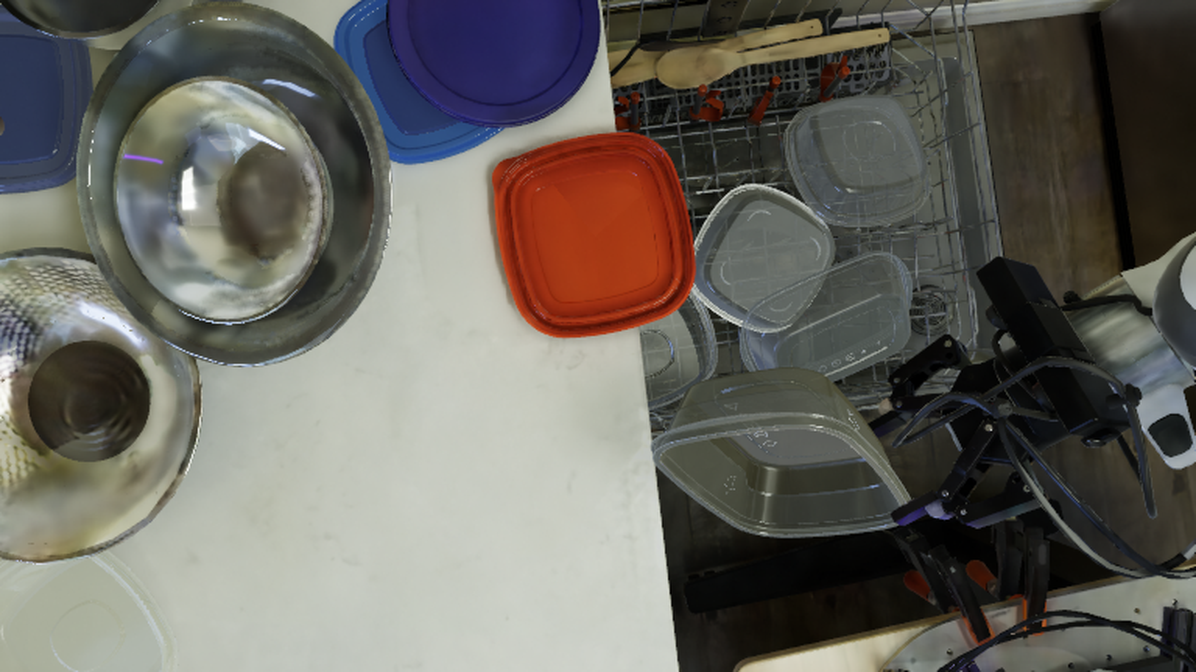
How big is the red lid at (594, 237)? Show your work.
Physical size ~ 17.8 cm
Edges: (575, 138), (614, 332)
Apparent size = sqrt((614 - 575)**2 + (332 - 138)**2) = 198 px
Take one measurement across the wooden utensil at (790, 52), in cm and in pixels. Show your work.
Physical size ~ 30.6 cm
Edges: (655, 72), (888, 39)
Apparent size = sqrt((888 - 655)**2 + (72 - 39)**2) = 235 px
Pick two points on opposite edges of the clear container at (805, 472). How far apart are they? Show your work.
Physical size ~ 16.4 cm
Edges: (655, 465), (881, 444)
Apparent size = sqrt((881 - 655)**2 + (465 - 444)**2) = 227 px
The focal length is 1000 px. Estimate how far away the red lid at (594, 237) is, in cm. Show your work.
Depth = focal length * physical size / apparent size = 1000 * 17.8 / 198 = 89.9 cm
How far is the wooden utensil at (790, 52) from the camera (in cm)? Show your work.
Depth = focal length * physical size / apparent size = 1000 * 30.6 / 235 = 130.2 cm
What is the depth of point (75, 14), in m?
0.898
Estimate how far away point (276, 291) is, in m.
0.836
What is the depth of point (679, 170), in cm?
167.1
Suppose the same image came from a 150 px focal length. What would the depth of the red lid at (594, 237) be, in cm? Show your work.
Depth = focal length * physical size / apparent size = 150 * 17.8 / 198 = 13.5 cm
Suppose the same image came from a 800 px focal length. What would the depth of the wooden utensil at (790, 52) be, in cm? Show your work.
Depth = focal length * physical size / apparent size = 800 * 30.6 / 235 = 104.2 cm
